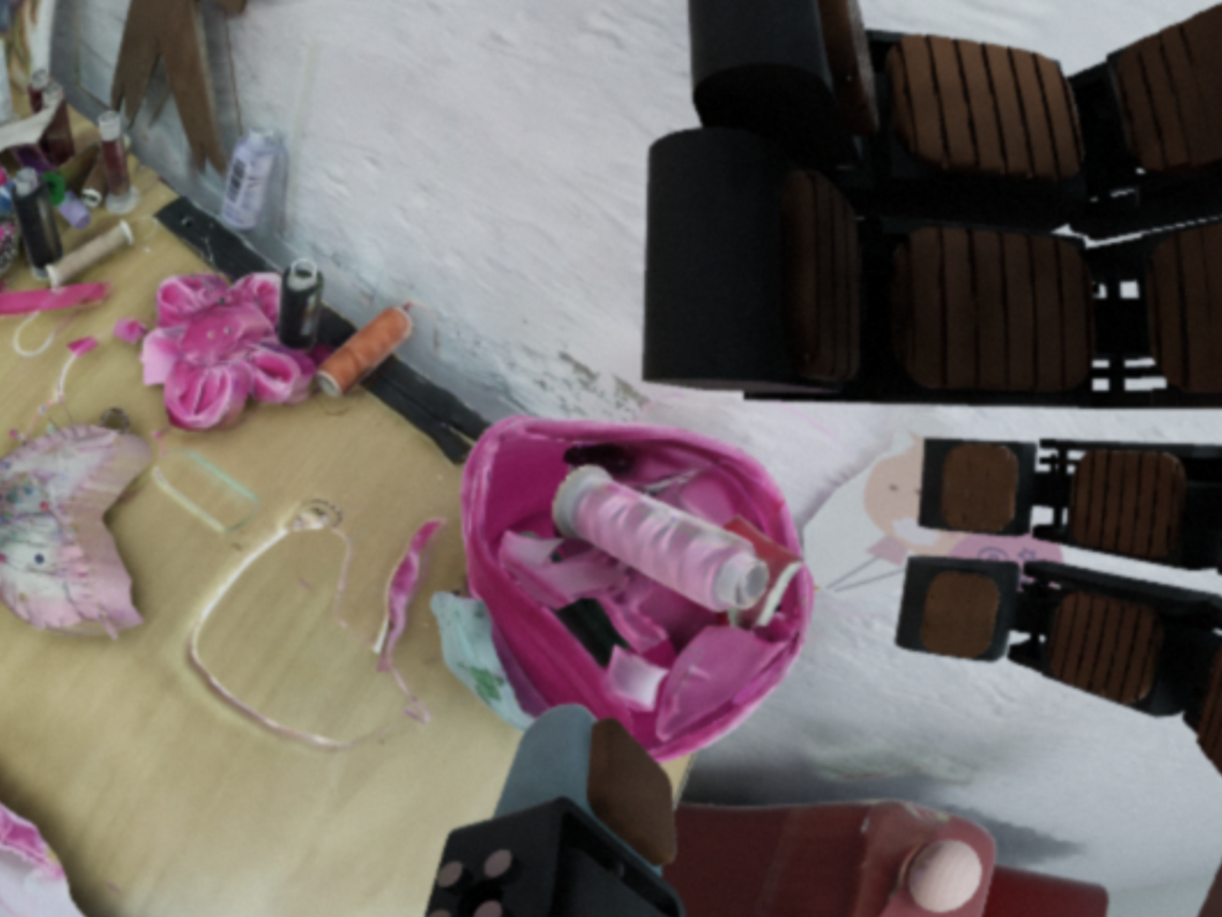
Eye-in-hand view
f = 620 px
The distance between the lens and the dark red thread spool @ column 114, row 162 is 24.1 centimeters.
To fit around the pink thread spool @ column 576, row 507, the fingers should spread 1.8 centimeters.
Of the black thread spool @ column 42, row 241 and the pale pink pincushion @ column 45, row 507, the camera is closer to the pale pink pincushion.
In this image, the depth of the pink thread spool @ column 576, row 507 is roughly 16.8 centimeters.
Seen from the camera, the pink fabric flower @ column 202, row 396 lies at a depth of 24.0 centimeters.
